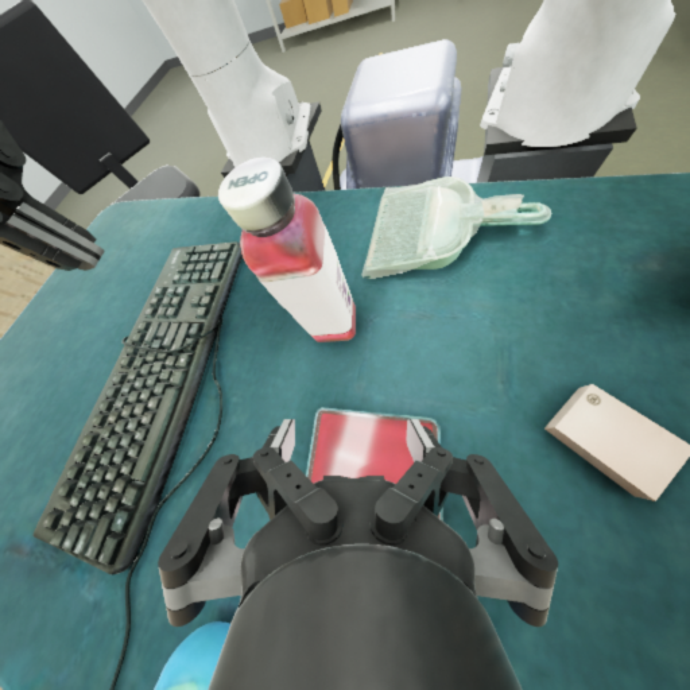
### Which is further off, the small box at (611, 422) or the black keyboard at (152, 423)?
The black keyboard

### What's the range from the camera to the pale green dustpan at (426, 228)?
About 300mm

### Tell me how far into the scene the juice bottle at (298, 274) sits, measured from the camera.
About 180mm

